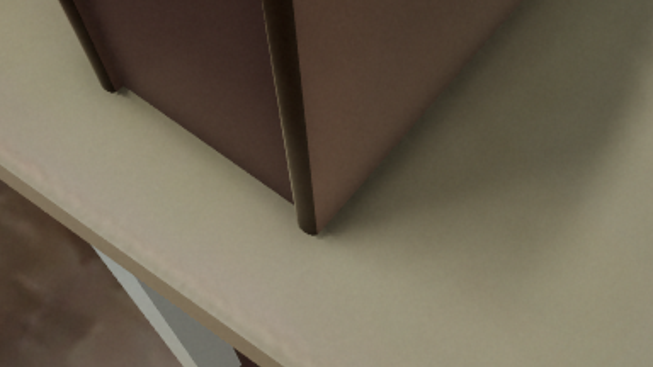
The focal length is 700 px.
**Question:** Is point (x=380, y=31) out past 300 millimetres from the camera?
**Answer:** No

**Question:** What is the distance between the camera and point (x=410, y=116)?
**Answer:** 240 millimetres

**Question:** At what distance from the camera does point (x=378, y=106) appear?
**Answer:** 209 millimetres

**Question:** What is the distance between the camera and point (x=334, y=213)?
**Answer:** 230 millimetres

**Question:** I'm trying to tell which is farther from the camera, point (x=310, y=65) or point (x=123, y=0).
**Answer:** Point (x=123, y=0)

